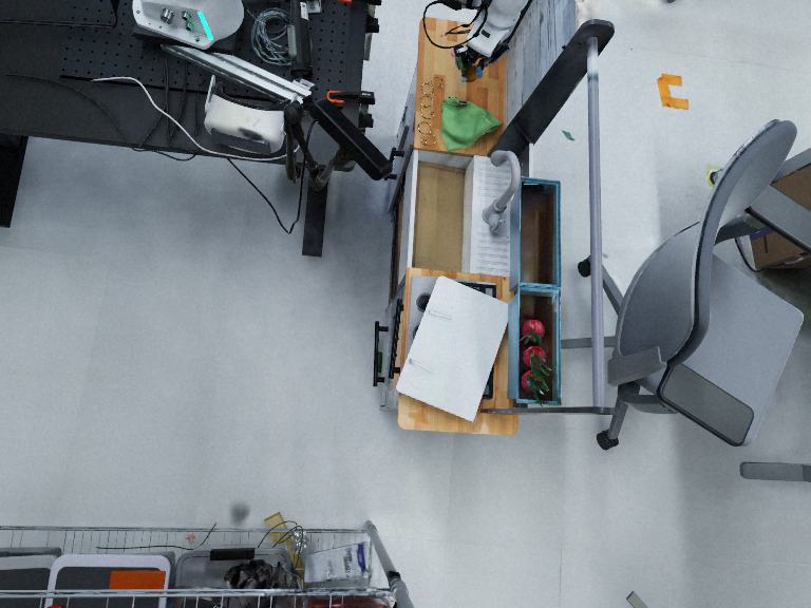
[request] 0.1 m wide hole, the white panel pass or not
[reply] Nope.
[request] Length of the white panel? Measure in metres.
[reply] Roughly 0.30 m.
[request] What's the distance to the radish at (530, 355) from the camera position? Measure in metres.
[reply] Roughly 1.21 m.
